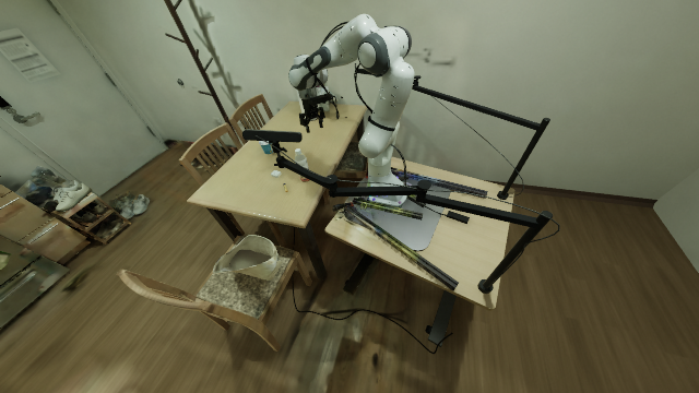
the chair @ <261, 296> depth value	4.1 ft
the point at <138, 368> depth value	4.7 ft
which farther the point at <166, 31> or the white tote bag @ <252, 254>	The point at <166, 31>
